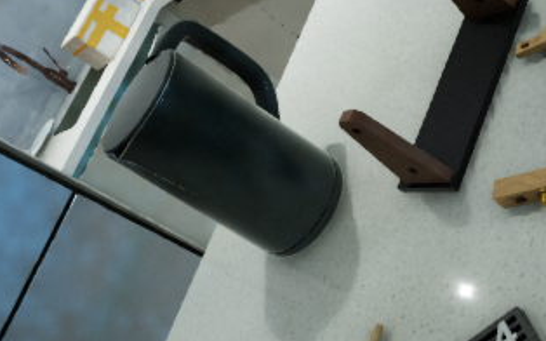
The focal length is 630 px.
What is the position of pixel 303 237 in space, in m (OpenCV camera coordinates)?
(0.033, 0.074, 0.693)

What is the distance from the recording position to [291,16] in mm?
1953

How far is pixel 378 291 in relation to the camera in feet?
1.914

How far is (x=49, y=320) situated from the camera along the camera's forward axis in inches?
74.75

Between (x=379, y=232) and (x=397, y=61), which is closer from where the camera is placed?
(x=379, y=232)

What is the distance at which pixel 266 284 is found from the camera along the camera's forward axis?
732 mm

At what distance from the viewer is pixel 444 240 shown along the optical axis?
1.811ft

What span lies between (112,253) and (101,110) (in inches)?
17.99

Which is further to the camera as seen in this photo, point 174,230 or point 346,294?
point 174,230

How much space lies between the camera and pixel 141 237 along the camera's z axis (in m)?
2.084

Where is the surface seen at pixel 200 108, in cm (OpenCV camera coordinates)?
(-7.0, -6.0, 61.7)

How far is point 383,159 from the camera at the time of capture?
22.93 inches

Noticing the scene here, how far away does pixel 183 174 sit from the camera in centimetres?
63.0

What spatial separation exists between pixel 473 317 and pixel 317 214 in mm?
235

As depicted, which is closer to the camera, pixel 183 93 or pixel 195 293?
pixel 183 93

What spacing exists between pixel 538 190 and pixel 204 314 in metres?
0.469

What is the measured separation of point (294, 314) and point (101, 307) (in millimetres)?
1471
